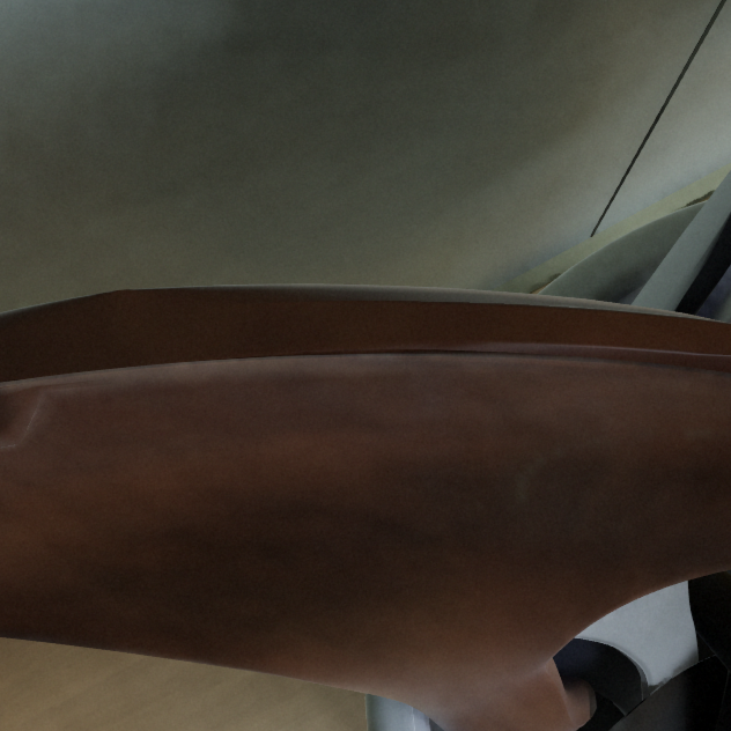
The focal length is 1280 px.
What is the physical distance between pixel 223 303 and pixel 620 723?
6.80 inches

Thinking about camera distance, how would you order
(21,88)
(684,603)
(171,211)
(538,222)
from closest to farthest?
(21,88)
(171,211)
(684,603)
(538,222)

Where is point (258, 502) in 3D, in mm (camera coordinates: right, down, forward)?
(-7, 9, 87)

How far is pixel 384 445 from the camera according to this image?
7.9cm

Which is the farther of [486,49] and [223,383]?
[486,49]

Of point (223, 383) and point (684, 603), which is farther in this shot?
point (684, 603)

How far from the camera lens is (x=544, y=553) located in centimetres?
10.1

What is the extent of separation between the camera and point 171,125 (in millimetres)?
141

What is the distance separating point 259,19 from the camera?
12.7 cm

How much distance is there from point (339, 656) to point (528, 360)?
0.218ft

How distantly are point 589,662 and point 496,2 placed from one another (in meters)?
0.124

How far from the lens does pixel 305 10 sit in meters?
0.130

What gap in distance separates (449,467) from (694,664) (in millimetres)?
174

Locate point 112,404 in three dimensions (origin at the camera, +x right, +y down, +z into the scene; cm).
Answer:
(-1.3, 0.2, 6.6)

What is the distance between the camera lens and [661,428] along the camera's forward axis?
7.1 cm

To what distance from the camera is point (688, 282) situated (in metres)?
0.081

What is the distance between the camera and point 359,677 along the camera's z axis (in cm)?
12.1
